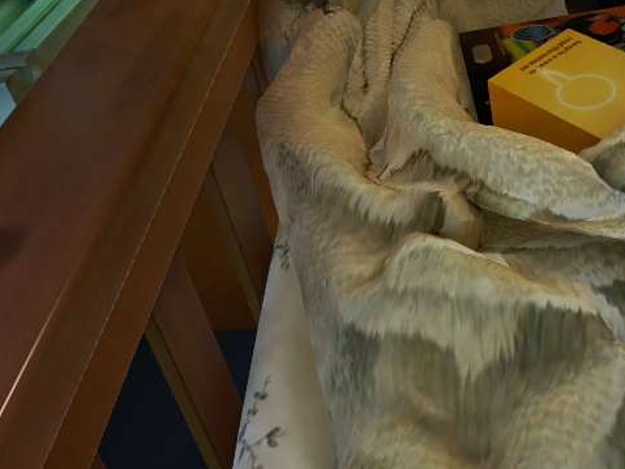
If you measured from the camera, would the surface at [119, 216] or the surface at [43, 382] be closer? surface at [43, 382]
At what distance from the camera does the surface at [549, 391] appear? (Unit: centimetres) 25.8
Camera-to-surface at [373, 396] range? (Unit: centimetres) 30.1
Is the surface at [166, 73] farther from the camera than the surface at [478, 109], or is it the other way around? surface at [478, 109]
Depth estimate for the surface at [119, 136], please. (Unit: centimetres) 29.2
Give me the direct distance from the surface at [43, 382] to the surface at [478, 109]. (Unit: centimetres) 27.3
